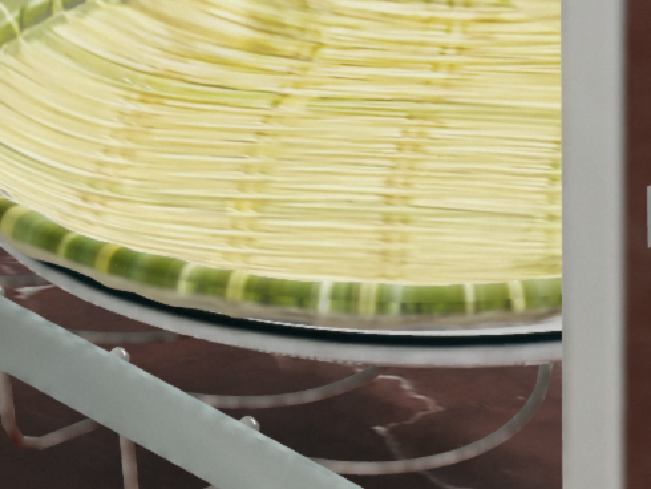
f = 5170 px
> I'm wondering how far the yellow plate @ (140, 132) is from the spot at (76, 55). [cm] Return JSON.
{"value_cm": 2.7}
> does the camera sit more than 50 cm from the yellow plate @ (140, 132)
Return JSON.
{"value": true}
> Is distance camera to the spot at (76, 55) smaller than 50 cm? Return JSON.
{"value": false}
> Need to know the nearer one: the spot at (269, 225) or the spot at (626, 420). Return JSON.
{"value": "spot at (626, 420)"}
> camera to the spot at (533, 266) distance pls
[cm] Return JSON.
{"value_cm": 88.6}
> distance camera the spot at (23, 324)
[cm] Return JSON.
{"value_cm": 83.9}
> From this vantage point, how far off is the spot at (312, 193)? [cm] Return JSON.
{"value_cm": 91.6}
> Judging from the image, how far is the spot at (533, 266) from the spot at (23, 324)? [cm] Return JSON.
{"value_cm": 9.7}
